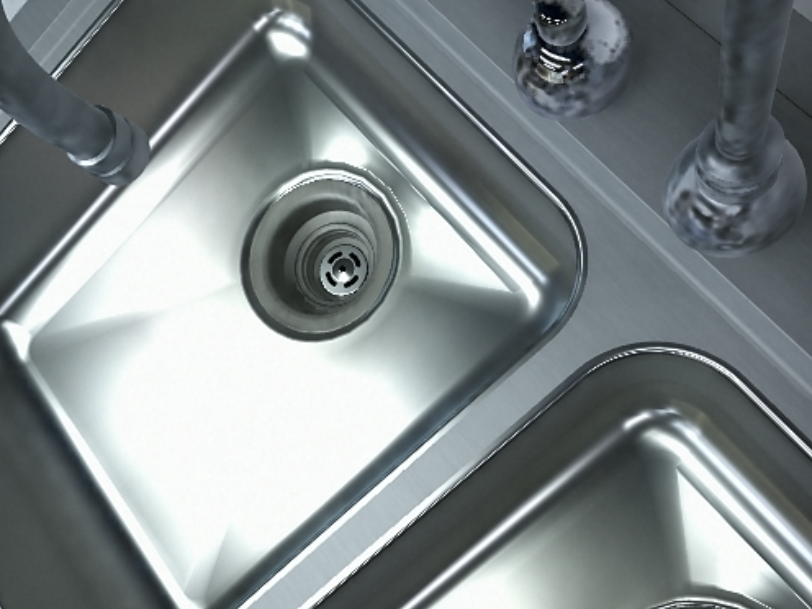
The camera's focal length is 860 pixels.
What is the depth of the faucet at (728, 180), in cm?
37.8
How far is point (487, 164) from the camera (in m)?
0.529
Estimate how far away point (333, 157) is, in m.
0.629
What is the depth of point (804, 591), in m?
0.477
